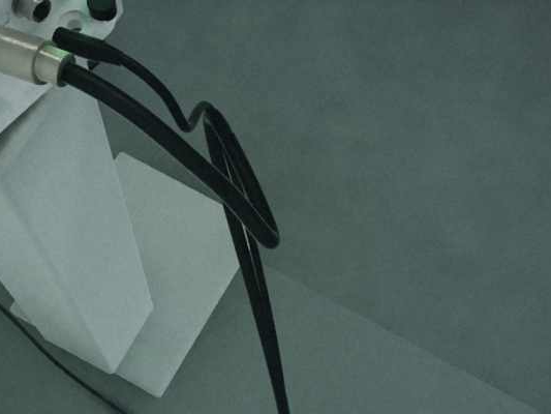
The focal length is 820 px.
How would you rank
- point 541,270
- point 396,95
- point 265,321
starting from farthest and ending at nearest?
point 396,95, point 541,270, point 265,321

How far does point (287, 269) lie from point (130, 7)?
18.45 inches

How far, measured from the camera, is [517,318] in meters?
1.063

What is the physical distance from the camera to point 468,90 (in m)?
1.193

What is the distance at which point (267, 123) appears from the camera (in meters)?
1.159

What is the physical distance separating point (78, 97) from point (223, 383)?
1.825 ft

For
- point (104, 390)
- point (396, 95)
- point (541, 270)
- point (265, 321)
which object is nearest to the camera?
point (265, 321)

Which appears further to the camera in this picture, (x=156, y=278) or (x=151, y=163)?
(x=151, y=163)

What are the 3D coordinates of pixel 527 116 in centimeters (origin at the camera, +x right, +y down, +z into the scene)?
(36.2, -13.0, 118.0)

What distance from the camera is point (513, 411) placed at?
1.017 m

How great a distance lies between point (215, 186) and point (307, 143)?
754 mm

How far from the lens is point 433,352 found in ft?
3.418

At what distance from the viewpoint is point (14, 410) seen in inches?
39.19

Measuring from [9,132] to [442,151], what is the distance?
82.0 centimetres

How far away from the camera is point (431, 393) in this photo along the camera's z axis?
1.022 metres

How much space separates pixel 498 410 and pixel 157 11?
0.735m

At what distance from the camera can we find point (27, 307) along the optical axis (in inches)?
34.05

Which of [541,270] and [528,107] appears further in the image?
[528,107]

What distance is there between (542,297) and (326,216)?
30.1 cm

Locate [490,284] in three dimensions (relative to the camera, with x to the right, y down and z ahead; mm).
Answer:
(282, 101, 1080)

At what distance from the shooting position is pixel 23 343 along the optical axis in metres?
1.027

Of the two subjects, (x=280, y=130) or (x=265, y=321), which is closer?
(x=265, y=321)

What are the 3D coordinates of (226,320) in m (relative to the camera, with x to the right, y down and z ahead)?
(-0.062, 0.144, 1.048)
